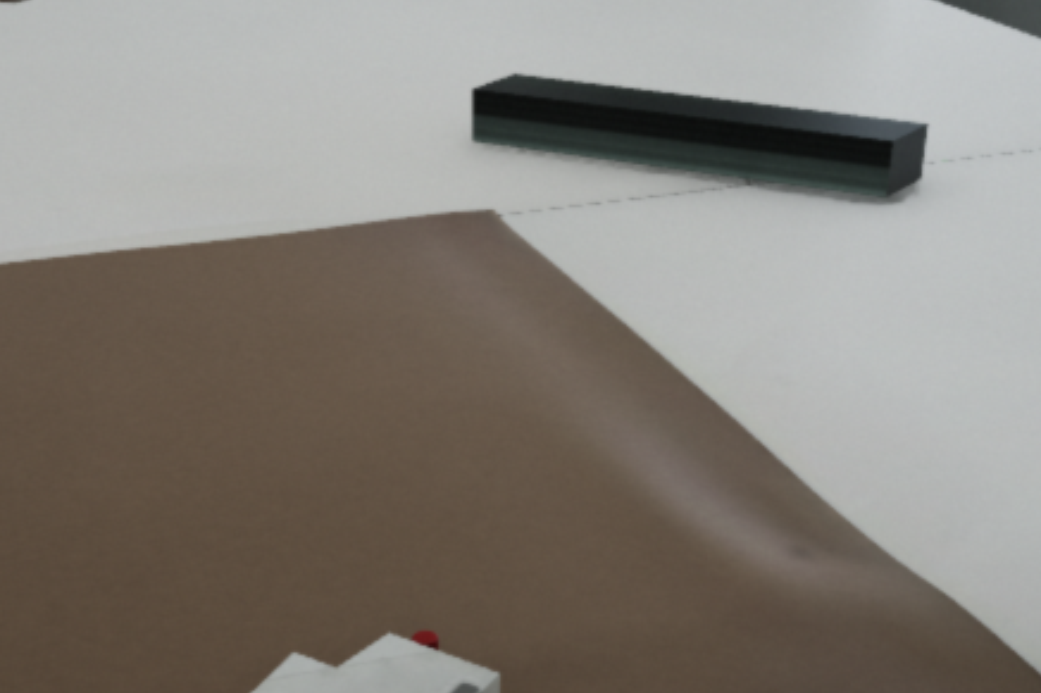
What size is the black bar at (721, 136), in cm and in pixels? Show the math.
True size ≈ 28.9 cm
Opposite edges: (471, 106), (923, 162)
Apparent size = √((923 - 471)² + (162 - 106)²) = 455 px
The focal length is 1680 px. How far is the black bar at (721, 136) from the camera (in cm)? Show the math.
Depth = focal length × true size / apparent size = 1680 × 28.9 / 455 = 106.7 cm
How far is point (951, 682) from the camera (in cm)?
56.7
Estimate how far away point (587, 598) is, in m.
0.606
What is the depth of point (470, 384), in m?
0.759
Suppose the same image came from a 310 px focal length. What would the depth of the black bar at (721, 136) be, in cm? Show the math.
Depth = focal length × true size / apparent size = 310 × 28.9 / 455 = 19.7 cm
